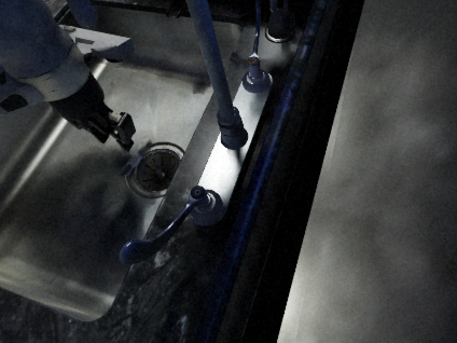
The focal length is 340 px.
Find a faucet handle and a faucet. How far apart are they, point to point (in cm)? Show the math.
Faucet handle: pixel (137, 249), depth ~ 32.1 cm
Faucet: pixel (232, 150), depth ~ 45.4 cm
Offset in the image plane ~ 12.6 cm
Depth offset = 45.4 - 32.1 = 13.3 cm
Straight-line distance = sqrt(offset in the image plane**2 + depth offset**2) = sqrt(12.6**2 + 13.3**2) = 18.3 cm
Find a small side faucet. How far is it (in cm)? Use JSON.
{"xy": [276, 23], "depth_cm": 55.2}
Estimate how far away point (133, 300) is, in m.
0.394
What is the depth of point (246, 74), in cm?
50.3
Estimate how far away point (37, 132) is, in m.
0.696
